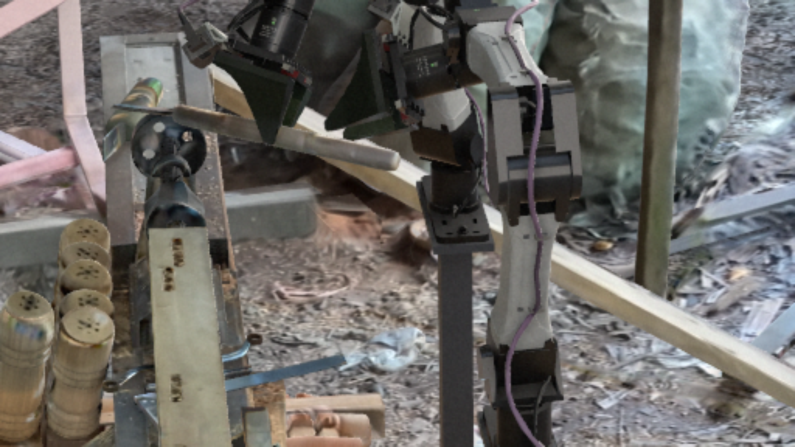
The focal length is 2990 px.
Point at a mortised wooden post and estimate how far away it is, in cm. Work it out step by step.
Pixel: (196, 359)
Opposite edges: (154, 339), (218, 335)
Size in pixels = sqrt((218 - 154)^2 + (339 - 335)^2) = 64 px
True size ≈ 7.0 cm
Distance = focal length * true size / size in pixels = 2990 * 7.0 / 64 = 327.0 cm
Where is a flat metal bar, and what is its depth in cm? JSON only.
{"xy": [315, 367], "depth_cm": 358.5}
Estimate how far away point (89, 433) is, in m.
3.653
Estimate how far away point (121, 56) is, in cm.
450.6
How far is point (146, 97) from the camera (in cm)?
426.5
